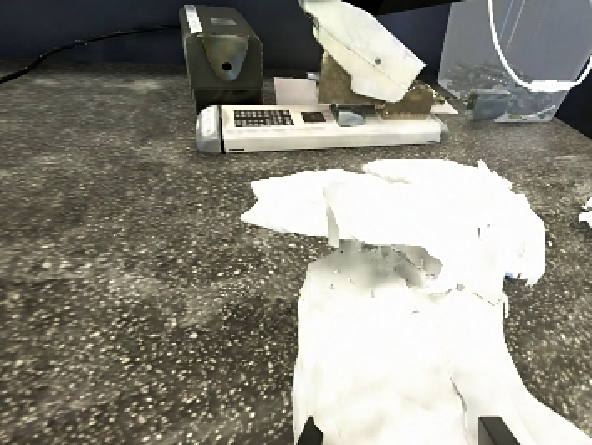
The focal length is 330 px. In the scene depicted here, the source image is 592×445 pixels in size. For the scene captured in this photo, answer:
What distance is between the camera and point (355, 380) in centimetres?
10.0

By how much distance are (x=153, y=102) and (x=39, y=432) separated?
38.0cm

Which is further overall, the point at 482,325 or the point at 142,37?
the point at 142,37

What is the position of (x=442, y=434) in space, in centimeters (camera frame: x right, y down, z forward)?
(3.6, 5.0, 7.6)

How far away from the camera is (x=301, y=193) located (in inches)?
5.22

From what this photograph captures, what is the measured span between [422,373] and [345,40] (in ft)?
1.122

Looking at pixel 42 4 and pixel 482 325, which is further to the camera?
pixel 42 4

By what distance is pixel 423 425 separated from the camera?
0.077m

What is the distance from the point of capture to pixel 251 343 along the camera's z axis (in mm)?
226

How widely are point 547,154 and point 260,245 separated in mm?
417

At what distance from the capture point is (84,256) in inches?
11.31

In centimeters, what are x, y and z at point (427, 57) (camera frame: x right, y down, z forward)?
(27.3, -33.4, 60.8)

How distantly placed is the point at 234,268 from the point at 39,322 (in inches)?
4.28

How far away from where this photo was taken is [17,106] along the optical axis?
1.520ft

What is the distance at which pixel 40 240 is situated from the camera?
30.2cm

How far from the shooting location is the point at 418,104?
400 mm

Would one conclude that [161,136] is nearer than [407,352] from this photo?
No
